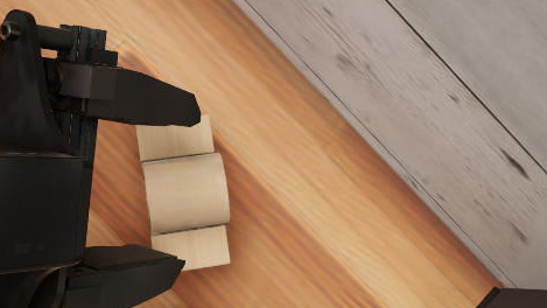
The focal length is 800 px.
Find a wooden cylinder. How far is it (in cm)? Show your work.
Position in the image: (200, 193)
Edges: (147, 198), (227, 186)
Apparent span = sqrt((227 - 147)**2 + (198 - 186)**2) = 81 px
Real span ~ 3.0 cm
Distance = focal length * real span / apparent span = 800 * 3.0 / 81 = 29.6 cm
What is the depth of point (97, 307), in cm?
24.4
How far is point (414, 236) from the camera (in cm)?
36.5
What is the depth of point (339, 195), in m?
0.36
